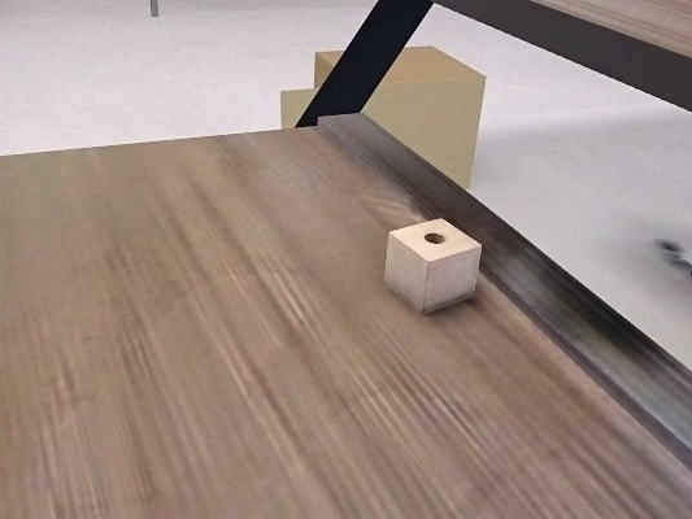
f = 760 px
distance from the spot at 684,84 to the square block @ 435,278 is roughly 13.7cm
The depth offset of the spot at 399,33 relative to the spot at 682,105 is 31.7cm.
Along the camera's viewing axis, the square block @ 435,278 is 32.2cm out.
From the viewpoint of this photo, the spot at 323,113 is 53.6cm away.
The distance separating the spot at 682,105 and the spot at 405,271 is roughly 14.5cm.
The distance of the spot at 453,7 from the spot at 323,113 is about 24.0cm.
Comparing how far the spot at 405,271 and the spot at 684,84 are from the camera, the nearer is the spot at 684,84.
